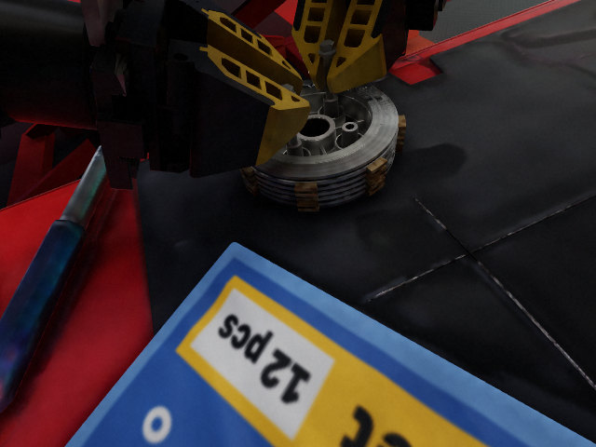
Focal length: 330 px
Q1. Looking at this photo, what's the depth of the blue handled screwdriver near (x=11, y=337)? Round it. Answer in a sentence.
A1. The blue handled screwdriver near (x=11, y=337) lies at roughly 6 in from the camera.

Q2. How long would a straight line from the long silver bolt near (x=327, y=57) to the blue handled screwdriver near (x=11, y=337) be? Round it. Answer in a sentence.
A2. The 3D distance between the long silver bolt near (x=327, y=57) and the blue handled screwdriver near (x=11, y=337) comes to 9 in.

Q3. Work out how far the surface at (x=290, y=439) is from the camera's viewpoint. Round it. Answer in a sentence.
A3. Relative to the camera, the surface at (x=290, y=439) sits at a depth of 5 in.

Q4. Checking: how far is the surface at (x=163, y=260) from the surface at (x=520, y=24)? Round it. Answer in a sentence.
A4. Taking depth into account, the surface at (x=163, y=260) and the surface at (x=520, y=24) are 15 in apart.

